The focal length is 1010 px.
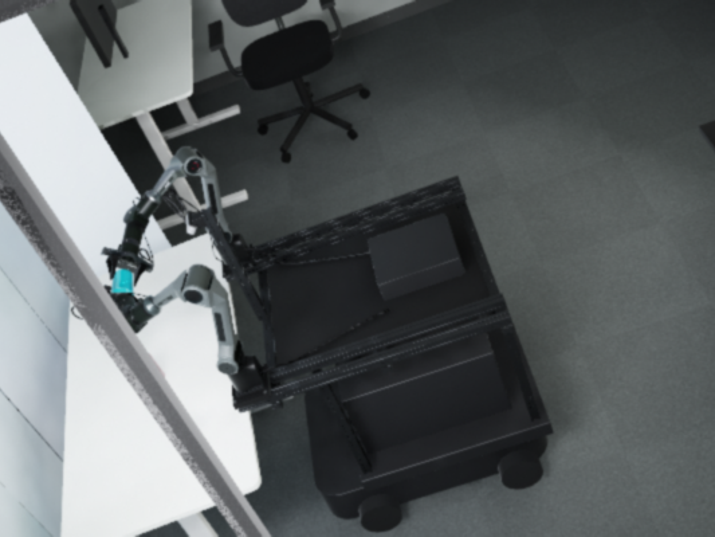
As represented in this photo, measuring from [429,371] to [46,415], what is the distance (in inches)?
52.72

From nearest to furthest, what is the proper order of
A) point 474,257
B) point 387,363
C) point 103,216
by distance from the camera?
point 387,363 → point 474,257 → point 103,216

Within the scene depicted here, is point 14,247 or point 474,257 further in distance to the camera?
point 14,247

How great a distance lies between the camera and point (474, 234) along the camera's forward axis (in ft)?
10.46

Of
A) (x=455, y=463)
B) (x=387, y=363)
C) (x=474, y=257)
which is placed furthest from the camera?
(x=455, y=463)

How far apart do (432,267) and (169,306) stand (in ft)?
3.22

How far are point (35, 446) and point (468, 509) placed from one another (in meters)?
1.45

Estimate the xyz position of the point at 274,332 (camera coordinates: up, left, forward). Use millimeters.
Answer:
(-198, 258, 3137)

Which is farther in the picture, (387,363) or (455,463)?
(455,463)

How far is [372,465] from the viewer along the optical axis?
3332 millimetres

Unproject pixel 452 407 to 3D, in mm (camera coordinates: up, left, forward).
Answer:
(-448, -307, 3275)

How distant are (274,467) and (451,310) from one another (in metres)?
1.22

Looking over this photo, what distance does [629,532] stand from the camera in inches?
123.97

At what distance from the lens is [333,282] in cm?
321.9

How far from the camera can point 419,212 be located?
3329 mm

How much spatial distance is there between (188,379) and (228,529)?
771mm

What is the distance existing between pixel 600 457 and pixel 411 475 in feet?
2.09

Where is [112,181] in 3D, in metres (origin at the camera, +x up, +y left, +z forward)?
(0.319, 0.906, 3.718)

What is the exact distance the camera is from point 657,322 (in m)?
3.71

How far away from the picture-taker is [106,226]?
3776 mm

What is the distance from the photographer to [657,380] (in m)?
3.53

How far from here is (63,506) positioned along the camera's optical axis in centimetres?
293.3
